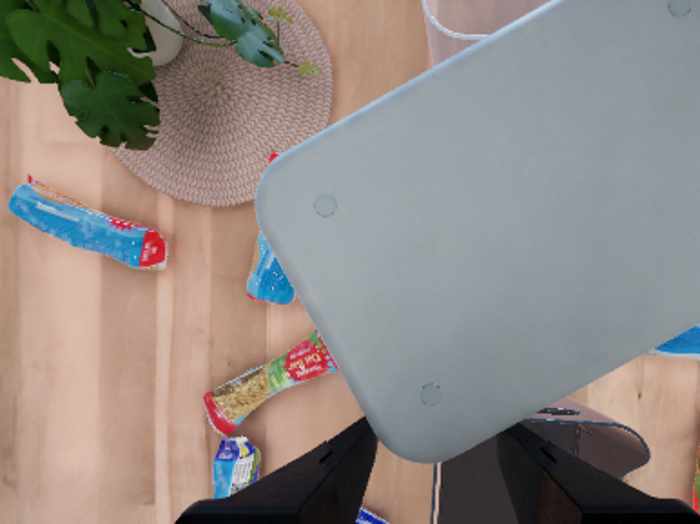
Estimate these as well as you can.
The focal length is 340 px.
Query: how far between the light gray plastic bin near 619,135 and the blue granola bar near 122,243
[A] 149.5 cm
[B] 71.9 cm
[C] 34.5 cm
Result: [C] 34.5 cm
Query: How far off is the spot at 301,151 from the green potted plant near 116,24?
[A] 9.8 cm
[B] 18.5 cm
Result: [B] 18.5 cm
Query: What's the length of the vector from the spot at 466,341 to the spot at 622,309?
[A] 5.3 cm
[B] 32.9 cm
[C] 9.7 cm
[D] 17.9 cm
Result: [A] 5.3 cm
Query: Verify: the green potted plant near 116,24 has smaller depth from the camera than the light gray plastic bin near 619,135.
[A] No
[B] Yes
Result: [A] No
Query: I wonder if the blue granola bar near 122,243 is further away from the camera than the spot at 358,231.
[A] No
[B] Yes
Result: [B] Yes
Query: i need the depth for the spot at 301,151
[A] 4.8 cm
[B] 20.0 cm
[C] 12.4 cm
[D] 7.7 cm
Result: [C] 12.4 cm
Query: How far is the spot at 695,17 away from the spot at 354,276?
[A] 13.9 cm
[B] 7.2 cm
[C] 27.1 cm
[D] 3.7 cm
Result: [A] 13.9 cm
